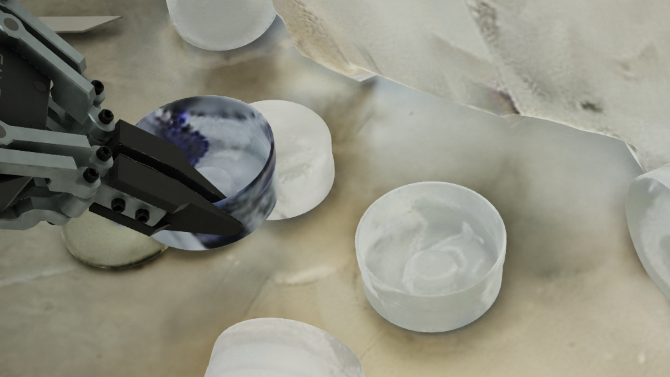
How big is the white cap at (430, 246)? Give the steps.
True size: about 6.6 cm
Opposite edges: (430, 181), (430, 332)
Size in the image = 332 - 181 = 151 px
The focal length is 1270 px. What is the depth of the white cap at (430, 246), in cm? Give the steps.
Depth = focal length * true size / size in the image = 1270 * 6.6 / 151 = 55.5 cm
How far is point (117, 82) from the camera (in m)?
0.64
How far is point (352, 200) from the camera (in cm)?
57.4
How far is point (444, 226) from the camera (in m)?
0.56
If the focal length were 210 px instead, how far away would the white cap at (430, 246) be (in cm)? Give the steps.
Depth = focal length * true size / size in the image = 210 * 6.6 / 151 = 9.2 cm
